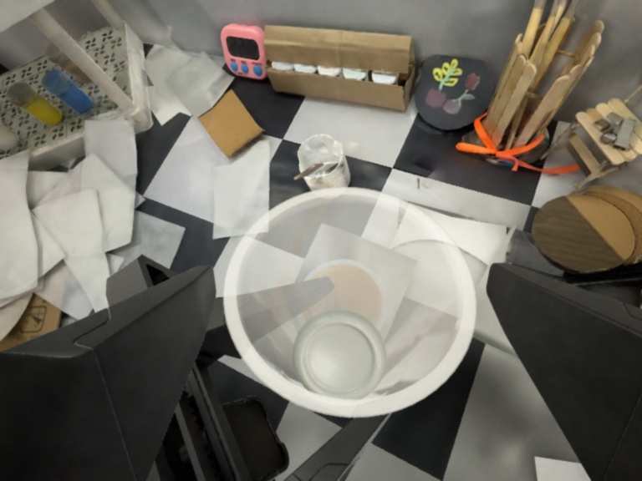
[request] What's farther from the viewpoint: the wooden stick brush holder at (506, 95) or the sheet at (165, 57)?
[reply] The sheet.
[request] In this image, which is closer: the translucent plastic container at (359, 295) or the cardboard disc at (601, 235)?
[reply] The translucent plastic container.
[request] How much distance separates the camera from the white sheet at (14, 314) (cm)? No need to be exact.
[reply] 41 cm.
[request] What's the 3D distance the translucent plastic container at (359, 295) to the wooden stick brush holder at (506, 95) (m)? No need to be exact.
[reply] 0.25 m.
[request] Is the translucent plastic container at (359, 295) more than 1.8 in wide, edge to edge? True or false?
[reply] True.
